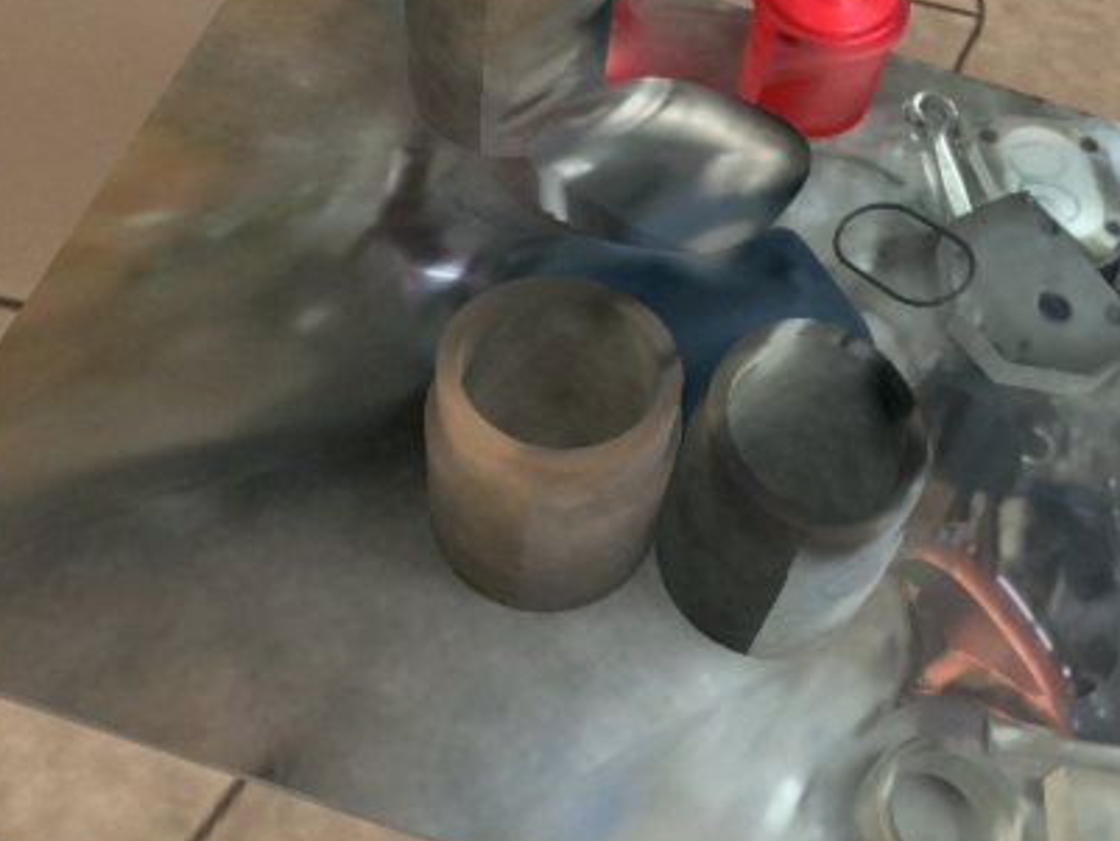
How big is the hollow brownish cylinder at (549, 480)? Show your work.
True size ≈ 16.4 cm
Edge pixels: (544, 611), (559, 276)
Size in pixels = √((559 − 544)² + (611 − 276)²) = 335 px
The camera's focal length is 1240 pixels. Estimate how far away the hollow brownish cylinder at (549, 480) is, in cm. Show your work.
Distance from the camera = focal length × true size ÷ size in pixels = 1240 × 16.4 ÷ 335 = 60.7 cm
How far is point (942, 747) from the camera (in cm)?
55.7
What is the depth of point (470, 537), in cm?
56.3
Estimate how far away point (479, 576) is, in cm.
58.9
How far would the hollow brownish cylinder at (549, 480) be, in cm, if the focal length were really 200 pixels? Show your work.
Distance from the camera = focal length × true size ÷ size in pixels = 200 × 16.4 ÷ 335 = 9.8 cm
